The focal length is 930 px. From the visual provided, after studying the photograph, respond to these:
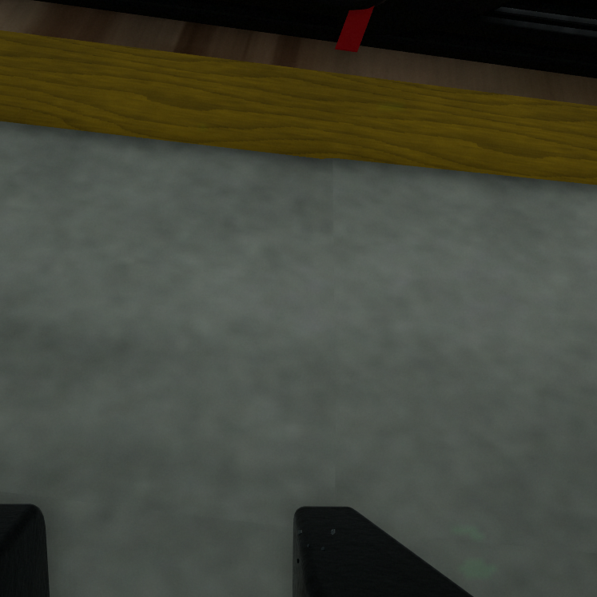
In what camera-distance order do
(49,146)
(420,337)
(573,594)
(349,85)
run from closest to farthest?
(573,594) < (420,337) < (49,146) < (349,85)

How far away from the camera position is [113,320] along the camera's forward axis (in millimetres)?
121

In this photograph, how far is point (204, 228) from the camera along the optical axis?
0.452 ft

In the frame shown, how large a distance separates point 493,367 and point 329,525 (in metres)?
0.068

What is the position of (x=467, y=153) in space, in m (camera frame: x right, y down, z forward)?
(0.032, -0.027, 0.177)

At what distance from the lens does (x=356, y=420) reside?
0.372 ft

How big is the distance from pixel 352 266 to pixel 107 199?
39mm

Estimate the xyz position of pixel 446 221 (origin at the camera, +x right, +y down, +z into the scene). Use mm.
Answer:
(23, -12, 146)

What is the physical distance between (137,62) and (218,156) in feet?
0.160

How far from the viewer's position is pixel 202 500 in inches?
4.02

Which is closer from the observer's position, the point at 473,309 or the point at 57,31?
the point at 473,309

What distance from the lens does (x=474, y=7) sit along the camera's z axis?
0.415m

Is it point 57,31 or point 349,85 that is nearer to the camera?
point 349,85

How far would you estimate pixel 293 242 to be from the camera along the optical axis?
0.138 meters

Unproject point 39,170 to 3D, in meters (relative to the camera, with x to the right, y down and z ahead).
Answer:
(-0.041, -0.020, 0.144)

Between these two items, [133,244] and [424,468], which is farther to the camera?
[133,244]

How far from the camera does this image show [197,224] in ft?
0.454

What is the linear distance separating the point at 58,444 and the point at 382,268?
0.177ft

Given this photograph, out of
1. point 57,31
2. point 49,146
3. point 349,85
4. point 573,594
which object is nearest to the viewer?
point 573,594

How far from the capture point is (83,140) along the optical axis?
15.2 centimetres

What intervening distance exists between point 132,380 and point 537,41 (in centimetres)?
35.8

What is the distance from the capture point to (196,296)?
0.126m
